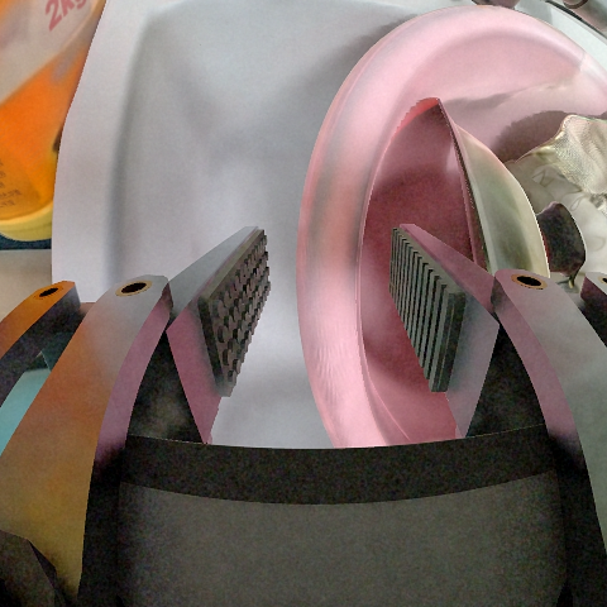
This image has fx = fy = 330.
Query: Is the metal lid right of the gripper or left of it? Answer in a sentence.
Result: It's right for the metal lid.
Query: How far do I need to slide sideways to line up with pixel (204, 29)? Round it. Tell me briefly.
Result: Probably 7 cm to the left.
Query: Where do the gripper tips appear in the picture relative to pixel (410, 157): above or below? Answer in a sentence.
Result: In the picture, the gripper tips are below pixel (410, 157).
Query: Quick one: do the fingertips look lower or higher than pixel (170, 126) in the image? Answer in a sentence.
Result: The fingertips are lower in the image.
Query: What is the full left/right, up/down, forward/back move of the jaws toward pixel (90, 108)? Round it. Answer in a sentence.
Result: Travel 11 cm to the left, 7 cm up and 4 cm forward.
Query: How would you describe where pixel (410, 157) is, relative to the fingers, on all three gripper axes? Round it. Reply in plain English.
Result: To get to pixel (410, 157): 7 cm to the right, 4 cm up and 17 cm forward.
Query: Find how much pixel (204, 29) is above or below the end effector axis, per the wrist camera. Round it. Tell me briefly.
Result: Target offset 12 cm up.
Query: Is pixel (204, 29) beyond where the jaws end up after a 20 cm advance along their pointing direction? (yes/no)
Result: no
